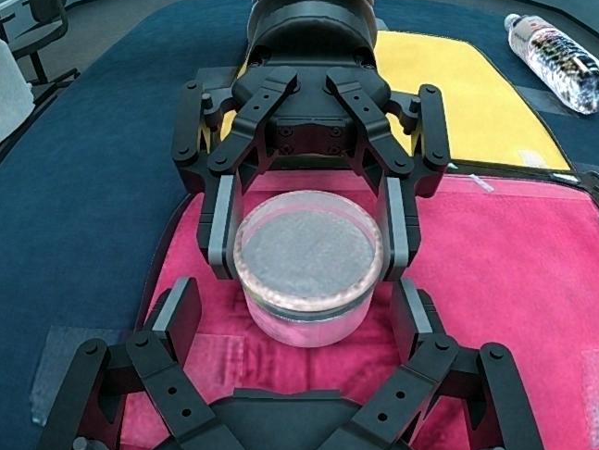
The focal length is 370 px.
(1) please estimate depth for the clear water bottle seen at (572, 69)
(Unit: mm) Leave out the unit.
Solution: 277
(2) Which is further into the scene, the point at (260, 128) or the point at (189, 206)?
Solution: point at (189, 206)
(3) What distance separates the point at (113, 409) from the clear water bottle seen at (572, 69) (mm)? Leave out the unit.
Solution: 444
